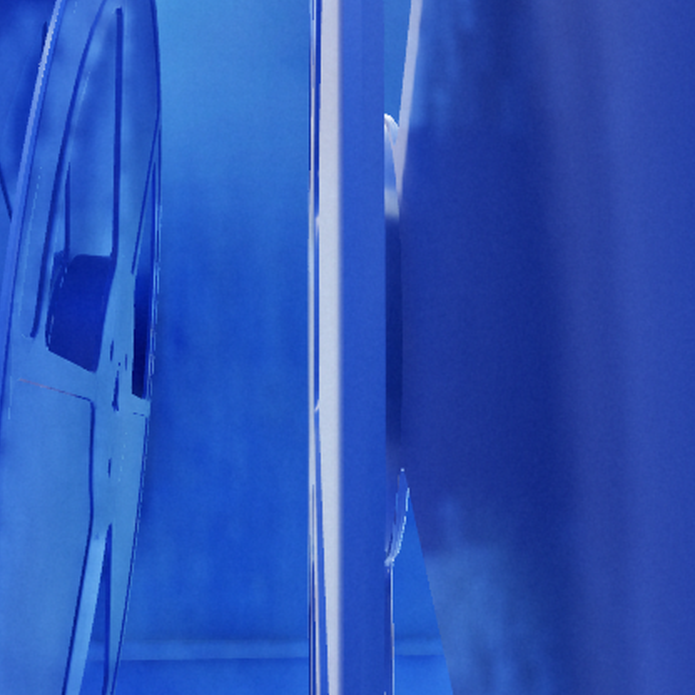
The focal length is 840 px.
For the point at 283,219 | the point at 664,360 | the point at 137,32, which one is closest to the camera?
the point at 664,360

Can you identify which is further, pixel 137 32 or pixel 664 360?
pixel 137 32

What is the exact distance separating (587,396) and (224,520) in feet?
1.475

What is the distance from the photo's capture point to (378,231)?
0.036m

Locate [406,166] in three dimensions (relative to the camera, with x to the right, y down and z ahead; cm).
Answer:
(1.0, -3.1, 14.5)

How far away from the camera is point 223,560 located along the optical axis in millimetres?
484

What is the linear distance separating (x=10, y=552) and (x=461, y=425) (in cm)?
10.9

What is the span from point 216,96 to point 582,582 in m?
0.461

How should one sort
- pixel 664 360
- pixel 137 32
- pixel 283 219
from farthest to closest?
pixel 283 219 > pixel 137 32 > pixel 664 360

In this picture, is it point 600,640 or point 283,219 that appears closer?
point 600,640

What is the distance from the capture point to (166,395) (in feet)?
1.553

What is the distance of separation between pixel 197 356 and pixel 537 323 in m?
0.426

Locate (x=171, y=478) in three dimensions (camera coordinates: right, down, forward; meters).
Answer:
(-0.101, 0.074, 0.475)

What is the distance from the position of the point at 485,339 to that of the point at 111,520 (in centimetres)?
26.6

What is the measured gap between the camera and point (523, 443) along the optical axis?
0.225 ft

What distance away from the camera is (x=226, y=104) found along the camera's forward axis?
1.571 ft

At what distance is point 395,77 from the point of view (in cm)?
50.6

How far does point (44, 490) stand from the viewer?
19.1 cm

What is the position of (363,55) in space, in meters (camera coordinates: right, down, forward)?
(0.001, -0.013, 0.037)

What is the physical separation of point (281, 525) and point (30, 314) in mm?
348

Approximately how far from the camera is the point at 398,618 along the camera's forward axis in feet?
1.686

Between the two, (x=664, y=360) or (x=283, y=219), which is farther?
(x=283, y=219)

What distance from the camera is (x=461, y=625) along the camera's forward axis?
0.315ft
